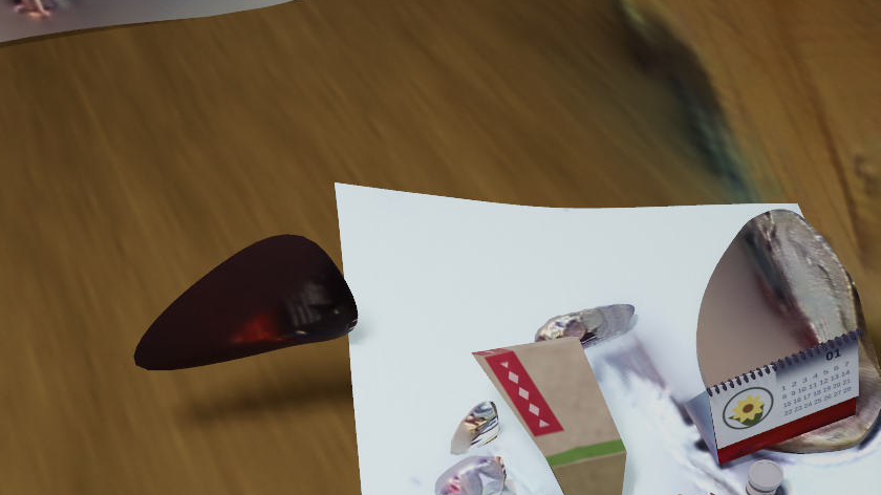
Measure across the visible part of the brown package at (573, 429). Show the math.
Real size ≈ 12.6 cm
Edge pixels: (540, 450), (608, 408)
Apparent size = sqrt((608 - 540)^2 + (450 - 408)^2) = 80 px
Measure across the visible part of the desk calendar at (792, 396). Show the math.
Real size ≈ 26.1 cm
Edge pixels: (700, 433), (858, 370)
Apparent size = sqrt((858 - 700)^2 + (433 - 370)^2) = 170 px
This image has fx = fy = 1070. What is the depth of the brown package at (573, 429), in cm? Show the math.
Depth = focal length * real size / apparent size = 1070 * 12.6 / 80 = 168.5 cm
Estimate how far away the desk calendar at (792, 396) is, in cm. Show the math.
Depth = focal length * real size / apparent size = 1070 * 26.1 / 170 = 164.3 cm
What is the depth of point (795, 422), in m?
1.72
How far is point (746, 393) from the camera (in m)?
1.66
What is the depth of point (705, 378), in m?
1.82
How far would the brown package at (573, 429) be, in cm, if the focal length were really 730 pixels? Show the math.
Depth = focal length * real size / apparent size = 730 * 12.6 / 80 = 115.0 cm
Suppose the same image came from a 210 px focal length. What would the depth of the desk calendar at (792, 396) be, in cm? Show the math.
Depth = focal length * real size / apparent size = 210 * 26.1 / 170 = 32.2 cm
